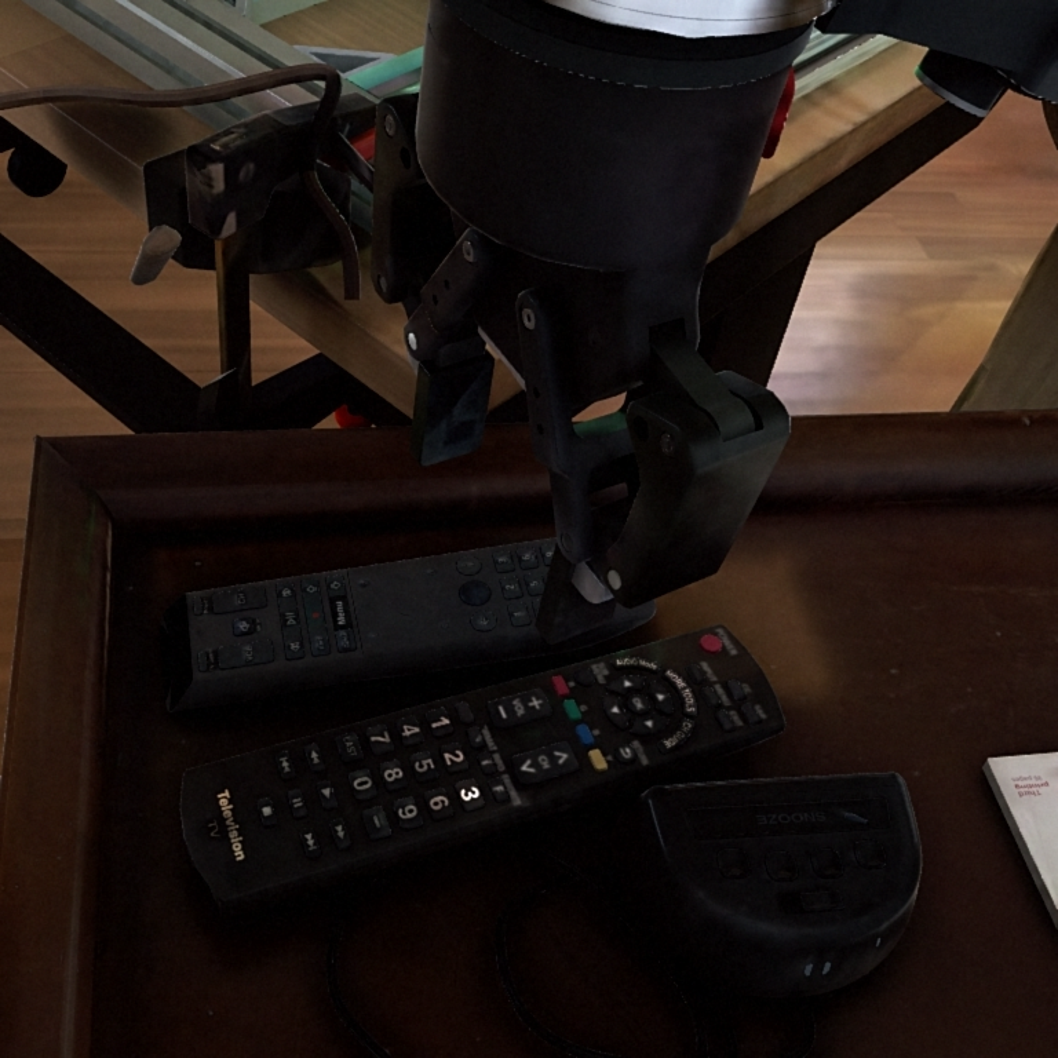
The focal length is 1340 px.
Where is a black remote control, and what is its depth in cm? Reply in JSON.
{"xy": [470, 745], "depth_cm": 45.6}
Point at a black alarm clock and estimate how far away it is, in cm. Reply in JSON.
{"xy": [762, 894], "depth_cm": 41.5}
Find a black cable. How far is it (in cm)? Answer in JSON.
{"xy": [685, 984], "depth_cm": 42.3}
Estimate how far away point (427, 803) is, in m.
0.438
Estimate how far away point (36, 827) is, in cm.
41.9
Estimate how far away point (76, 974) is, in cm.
39.8
